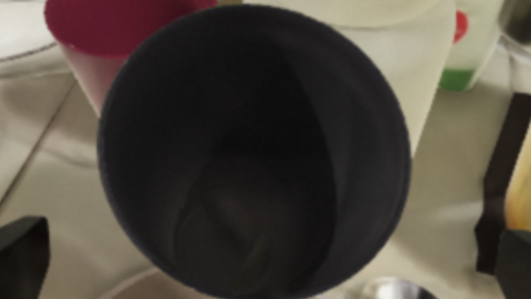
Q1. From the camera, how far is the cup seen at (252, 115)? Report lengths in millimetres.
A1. The estimated depth of the cup seen at (252, 115) from the camera is 206 millimeters.

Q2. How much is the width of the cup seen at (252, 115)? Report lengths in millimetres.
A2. To grasp the cup seen at (252, 115), the gripper must open about 79 millimeters.

